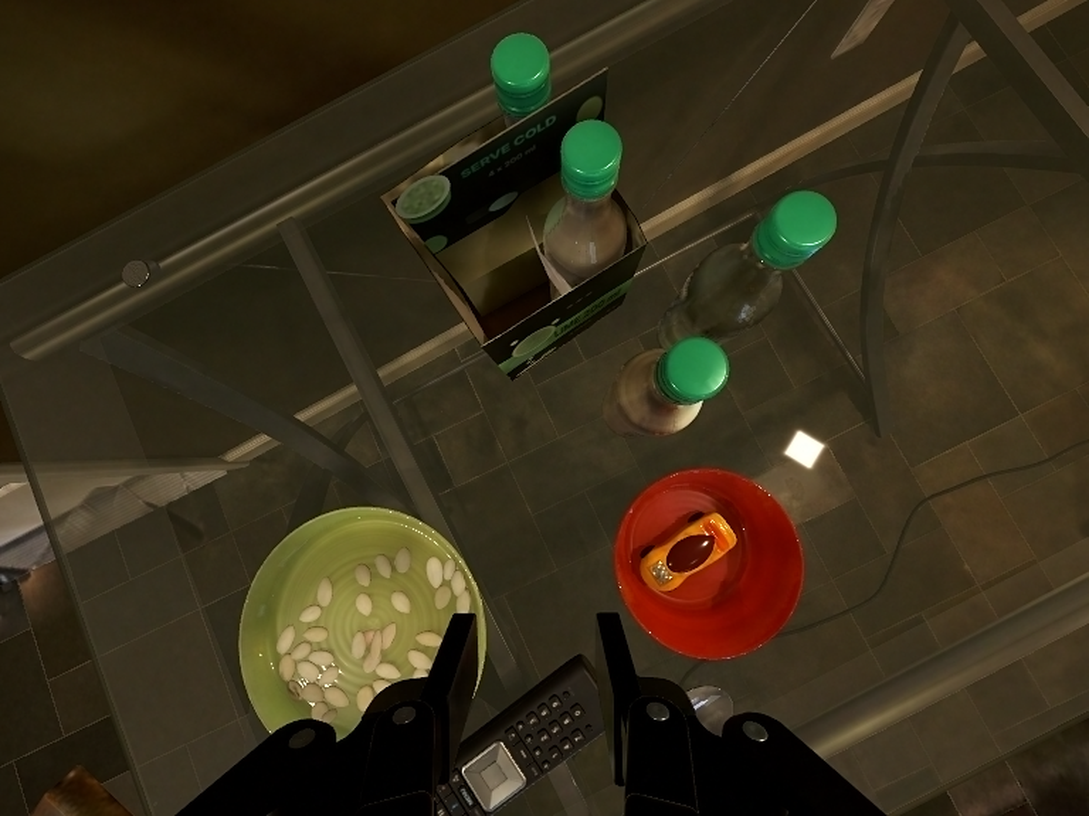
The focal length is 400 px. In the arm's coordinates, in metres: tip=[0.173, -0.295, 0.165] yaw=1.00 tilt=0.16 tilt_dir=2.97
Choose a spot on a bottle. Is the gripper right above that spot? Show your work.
Bottle: pixel (628, 395)
Where the gripper would land: (555, 529)
Offset right in the image ≈ 0.042 m
Offset up in the image ≈ 0.091 m
Image right, in the arm's axes = (cos(yaw), sin(yaw)) = (cos(1.00), sin(1.00)) = (0.540, 0.841)
Image up, in the arm's axes = (-sin(yaw), cos(yaw)) = (-0.841, 0.540)
Move = offset right * image right + offset up * image up = 0.042 * (0.540, 0.841) + 0.091 * (-0.841, 0.540) = (-0.054, 0.084) m
Target = tip + move = (0.173, -0.295) + (-0.054, 0.084) = (0.119, -0.211) m
Distance to move = sqrt((-0.054)^2 + 0.084^2) = 0.100 m
Lined up (within 0.02 m)? 0.100 >= 0.02, so no
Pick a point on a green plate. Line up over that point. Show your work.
Green plate: pixel (376, 529)
Where the gripper would land: (555, 529)
Offset right in the image ≈ -0.141 m
Offset up in the image ≈ -0.002 m
Image right, in the arm's axes = (cos(yaw), sin(yaw)) = (cos(1.00), sin(1.00)) = (0.540, 0.841)
Image up, in the arm's axes = (-sin(yaw), cos(yaw)) = (-0.841, 0.540)
Move = offset right * image right + offset up * image up = -0.141 * (0.540, 0.841) + (-0.002) * (-0.841, 0.540) = (-0.074, -0.120) m
Target = tip + move = (0.173, -0.295) + (-0.074, -0.120) = (0.099, -0.415) m
Distance to move = sqrt((-0.074)^2 + (-0.120)^2) = 0.141 m
Already lined up (within 0.02 m)? 0.141 >= 0.02, so no
